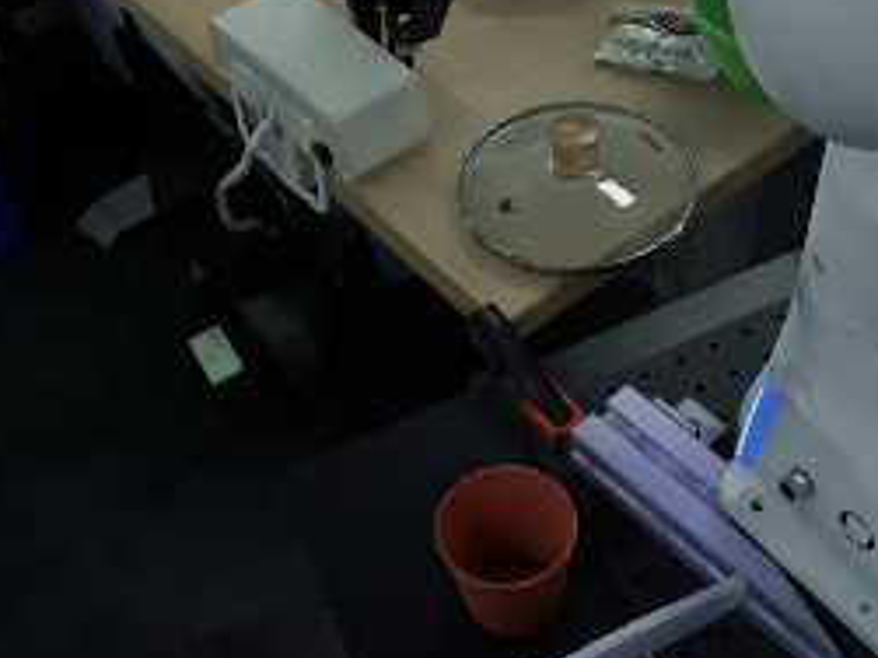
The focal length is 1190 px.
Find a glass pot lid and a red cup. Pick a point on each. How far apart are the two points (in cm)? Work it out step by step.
Glass pot lid: pixel (631, 194), depth ≈ 80.9 cm
Red cup: pixel (522, 551), depth ≈ 70.6 cm
Difference across the image ≈ 24.5 cm
Depth difference = 80.9 − 70.6 = 10.3 cm
Total distance = √(difference across the image² + depth difference²) = √(24.5² + 10.3²) = 26.6 cm
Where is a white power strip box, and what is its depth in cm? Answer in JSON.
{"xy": [281, 78], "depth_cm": 85.6}
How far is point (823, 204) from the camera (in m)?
0.51
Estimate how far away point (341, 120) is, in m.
0.83
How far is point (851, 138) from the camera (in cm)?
37.3
